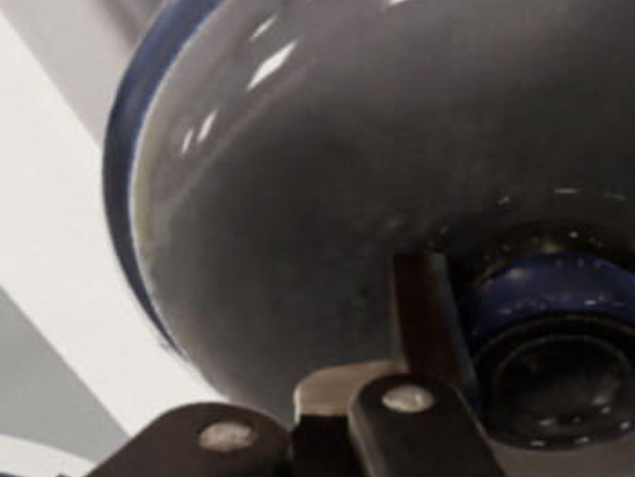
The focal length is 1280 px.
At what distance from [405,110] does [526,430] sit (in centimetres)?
4.7

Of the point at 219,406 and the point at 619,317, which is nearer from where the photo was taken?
the point at 219,406

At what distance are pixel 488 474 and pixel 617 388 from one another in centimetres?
5.7

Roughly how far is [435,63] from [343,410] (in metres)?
0.042

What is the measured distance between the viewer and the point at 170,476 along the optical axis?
0.110 m

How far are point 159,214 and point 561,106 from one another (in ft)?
0.177

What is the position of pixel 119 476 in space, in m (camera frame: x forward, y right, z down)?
(0.110, -0.017, 0.020)

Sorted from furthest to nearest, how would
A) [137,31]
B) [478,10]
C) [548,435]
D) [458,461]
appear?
[137,31] → [548,435] → [478,10] → [458,461]

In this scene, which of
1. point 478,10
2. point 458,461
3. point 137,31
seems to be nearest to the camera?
point 458,461

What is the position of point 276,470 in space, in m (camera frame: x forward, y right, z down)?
(0.114, -0.004, 0.021)

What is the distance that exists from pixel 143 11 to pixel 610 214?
3.44 inches

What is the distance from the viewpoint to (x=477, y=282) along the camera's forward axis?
16.6 centimetres

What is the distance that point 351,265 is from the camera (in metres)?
0.168

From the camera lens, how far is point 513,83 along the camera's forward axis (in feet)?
0.484

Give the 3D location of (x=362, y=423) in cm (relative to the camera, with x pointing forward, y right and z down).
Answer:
(11.8, 0.4, 1.7)

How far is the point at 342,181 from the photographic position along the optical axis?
15.8cm

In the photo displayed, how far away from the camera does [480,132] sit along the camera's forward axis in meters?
0.152

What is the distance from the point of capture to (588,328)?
0.153 meters

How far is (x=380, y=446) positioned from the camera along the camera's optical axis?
0.113 meters

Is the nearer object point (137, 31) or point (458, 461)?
point (458, 461)

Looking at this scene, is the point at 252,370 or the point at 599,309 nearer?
the point at 599,309

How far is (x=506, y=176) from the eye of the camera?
156 mm

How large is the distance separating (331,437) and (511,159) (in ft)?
0.152
